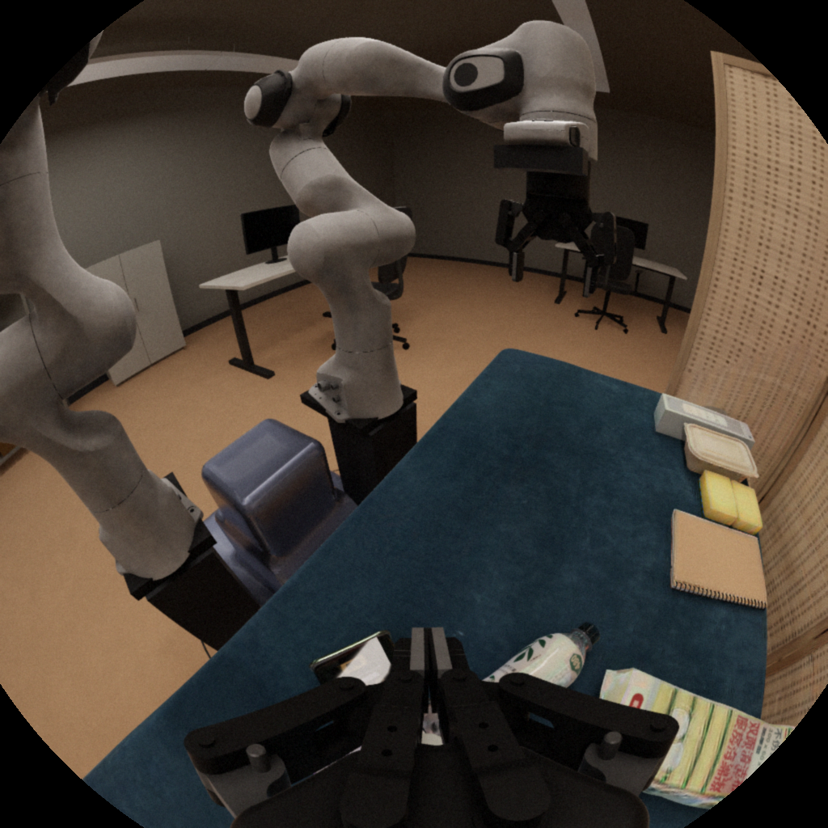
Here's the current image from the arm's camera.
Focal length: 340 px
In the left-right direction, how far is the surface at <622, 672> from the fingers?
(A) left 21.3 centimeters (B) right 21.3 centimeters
(B)

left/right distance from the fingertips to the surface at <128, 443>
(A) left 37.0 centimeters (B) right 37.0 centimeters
(A)

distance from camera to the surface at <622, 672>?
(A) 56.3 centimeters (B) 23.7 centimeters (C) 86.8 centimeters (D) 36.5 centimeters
(B)

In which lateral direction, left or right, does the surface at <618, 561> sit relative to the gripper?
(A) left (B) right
(B)

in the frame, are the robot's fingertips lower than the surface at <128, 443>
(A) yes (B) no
(A)

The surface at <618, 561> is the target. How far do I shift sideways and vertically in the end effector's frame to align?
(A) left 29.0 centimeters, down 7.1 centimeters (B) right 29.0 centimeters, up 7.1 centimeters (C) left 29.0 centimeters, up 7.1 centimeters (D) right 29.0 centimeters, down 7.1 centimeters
(D)

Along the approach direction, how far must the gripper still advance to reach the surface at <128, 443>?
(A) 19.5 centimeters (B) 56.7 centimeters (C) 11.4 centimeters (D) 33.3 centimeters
(A)

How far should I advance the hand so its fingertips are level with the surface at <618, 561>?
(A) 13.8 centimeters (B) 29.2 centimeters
(B)

